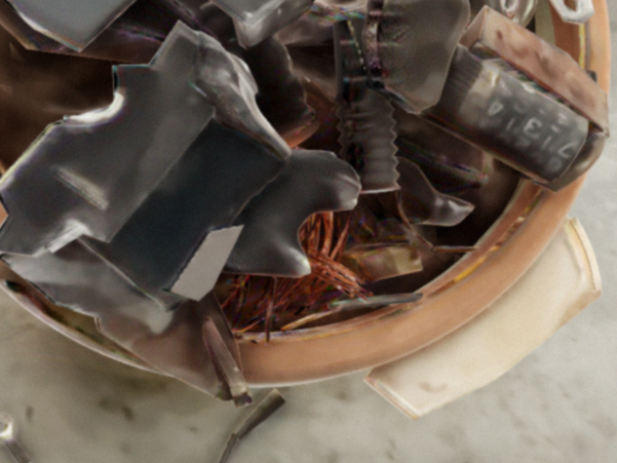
Prompt: Quick one: depth of the dark electrical component at 518,76 in metres?
Response: 0.182 metres

Prompt: Of the two, the spot at 319,310 and the spot at 279,251, which one is farther back?
Response: the spot at 319,310

Prompt: Seen from the camera, which is farther off, the cream pot at 526,304 or the dark wire at 266,406?
Response: the dark wire

Prompt: how far away is the dark ribbed component at 377,60 from the camera in this shot
I need it in metres.
Response: 0.176 metres

